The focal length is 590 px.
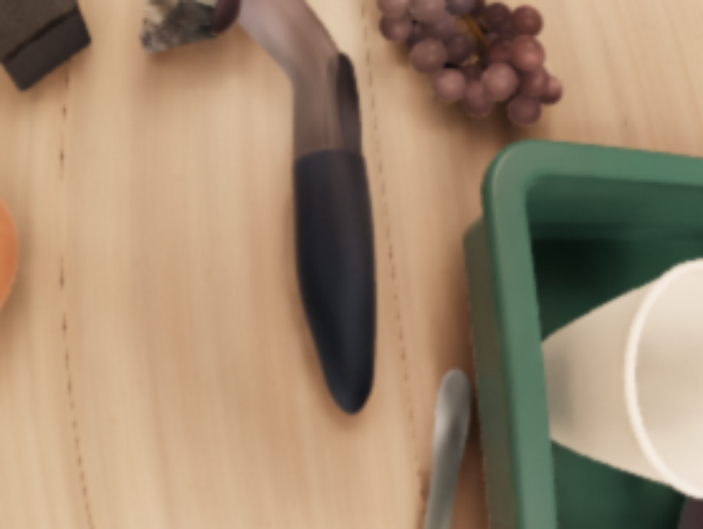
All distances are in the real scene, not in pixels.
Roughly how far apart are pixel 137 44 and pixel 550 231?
232 mm

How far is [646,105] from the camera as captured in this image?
0.325 m

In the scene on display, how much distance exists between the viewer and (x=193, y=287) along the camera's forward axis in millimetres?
259

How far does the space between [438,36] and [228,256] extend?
0.472 ft

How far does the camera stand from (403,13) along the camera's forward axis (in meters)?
0.272

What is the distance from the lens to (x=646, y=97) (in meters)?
0.327

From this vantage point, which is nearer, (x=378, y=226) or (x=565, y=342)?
(x=565, y=342)

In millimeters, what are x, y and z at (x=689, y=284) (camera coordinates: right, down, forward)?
(130, 5, 204)

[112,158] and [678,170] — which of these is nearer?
[678,170]

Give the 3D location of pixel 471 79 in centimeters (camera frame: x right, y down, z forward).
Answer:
(5.8, -9.5, 28.8)

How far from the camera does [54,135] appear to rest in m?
0.264

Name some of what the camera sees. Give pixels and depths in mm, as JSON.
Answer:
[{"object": "white cup", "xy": [661, 380], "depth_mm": 254}]

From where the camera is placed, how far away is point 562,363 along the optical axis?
8.85 inches

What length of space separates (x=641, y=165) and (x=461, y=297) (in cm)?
10.4

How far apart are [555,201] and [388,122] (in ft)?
0.304

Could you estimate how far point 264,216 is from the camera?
27.1 cm

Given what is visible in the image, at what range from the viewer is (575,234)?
0.292 metres
